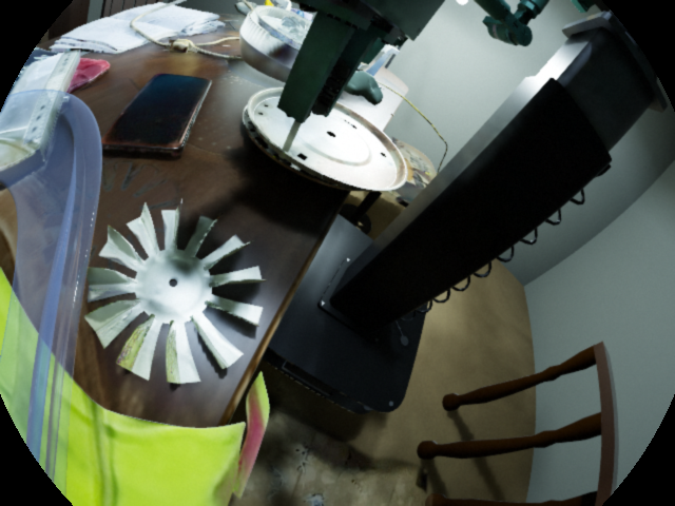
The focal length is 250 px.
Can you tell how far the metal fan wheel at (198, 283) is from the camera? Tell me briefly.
11.5cm, roughly.
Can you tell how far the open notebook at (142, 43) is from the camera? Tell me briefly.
22.4cm, roughly.
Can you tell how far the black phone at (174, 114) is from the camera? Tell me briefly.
16.3cm, roughly.
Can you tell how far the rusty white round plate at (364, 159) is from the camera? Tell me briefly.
24.6cm, roughly.
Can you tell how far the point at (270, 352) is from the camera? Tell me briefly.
55.8cm, roughly.
